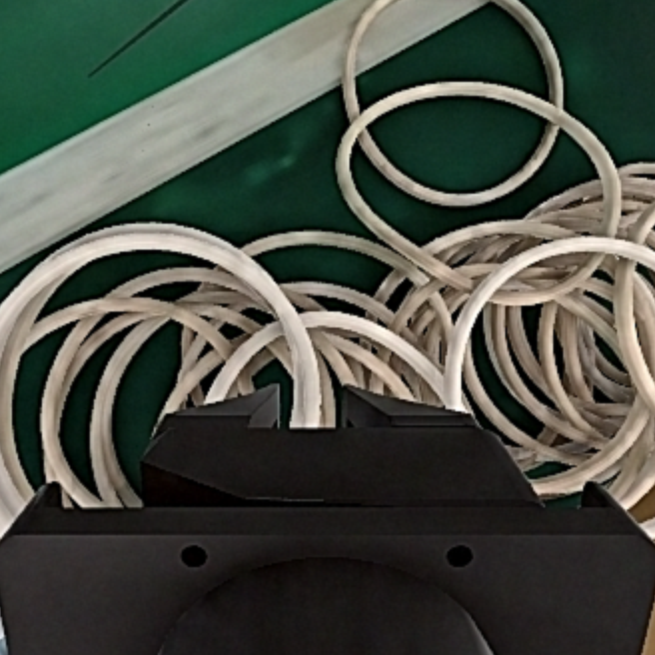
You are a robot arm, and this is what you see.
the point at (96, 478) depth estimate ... 25.9cm.
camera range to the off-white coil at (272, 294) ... 21.1cm.
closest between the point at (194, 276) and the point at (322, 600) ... The point at (322, 600).
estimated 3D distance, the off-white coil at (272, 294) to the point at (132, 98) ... 15.1cm.
